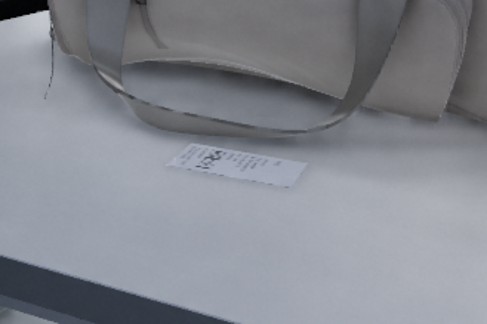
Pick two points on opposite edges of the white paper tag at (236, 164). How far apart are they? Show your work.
Real size ≈ 9.1 cm
Opposite edges: (177, 154), (300, 175)
Size in pixels = sqrt((300 - 177)^2 + (175 - 154)^2) = 125 px
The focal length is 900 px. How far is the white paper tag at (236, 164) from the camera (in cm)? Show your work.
Distance from the camera = focal length * real size / size in pixels = 900 * 9.1 / 125 = 65.5 cm
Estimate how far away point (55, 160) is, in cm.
61.6
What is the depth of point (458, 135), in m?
0.76
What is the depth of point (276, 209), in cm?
57.3
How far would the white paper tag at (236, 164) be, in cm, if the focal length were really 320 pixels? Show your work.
Distance from the camera = focal length * real size / size in pixels = 320 * 9.1 / 125 = 23.3 cm
